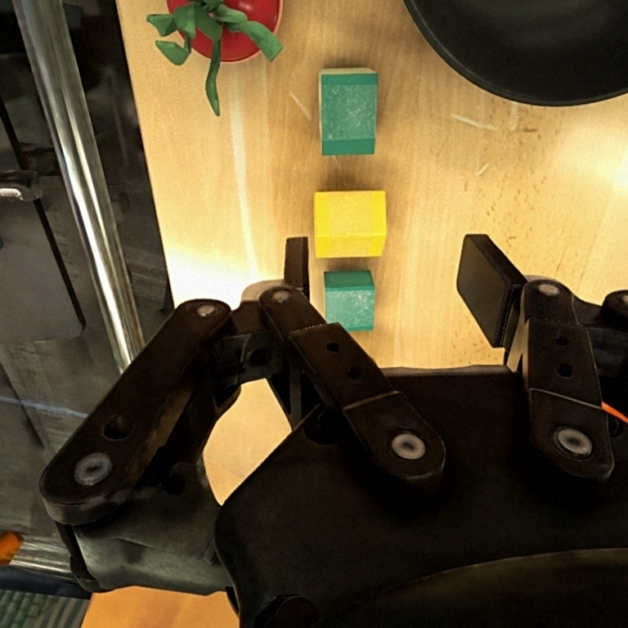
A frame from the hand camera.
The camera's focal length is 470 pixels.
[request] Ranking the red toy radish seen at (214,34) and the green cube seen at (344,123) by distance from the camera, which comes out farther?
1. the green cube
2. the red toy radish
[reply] 1
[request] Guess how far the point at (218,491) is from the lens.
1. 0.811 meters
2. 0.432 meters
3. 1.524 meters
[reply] 2
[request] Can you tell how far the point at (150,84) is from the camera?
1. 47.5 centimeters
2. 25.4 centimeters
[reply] 2
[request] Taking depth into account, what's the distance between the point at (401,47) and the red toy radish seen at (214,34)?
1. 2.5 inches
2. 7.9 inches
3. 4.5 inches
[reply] 3
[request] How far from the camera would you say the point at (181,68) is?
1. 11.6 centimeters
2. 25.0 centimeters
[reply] 2
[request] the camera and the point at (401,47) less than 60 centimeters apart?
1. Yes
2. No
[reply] 1
